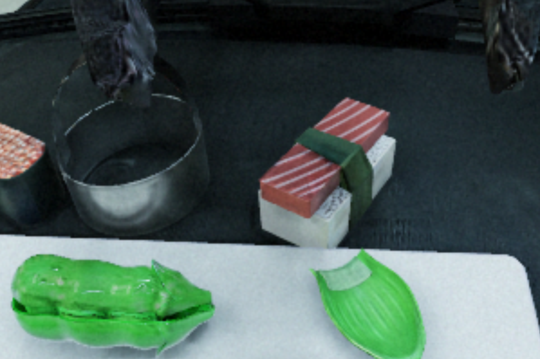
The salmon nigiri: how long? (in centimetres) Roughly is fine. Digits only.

8

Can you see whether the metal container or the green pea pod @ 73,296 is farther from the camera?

metal container

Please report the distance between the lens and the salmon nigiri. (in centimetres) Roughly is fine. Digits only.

23

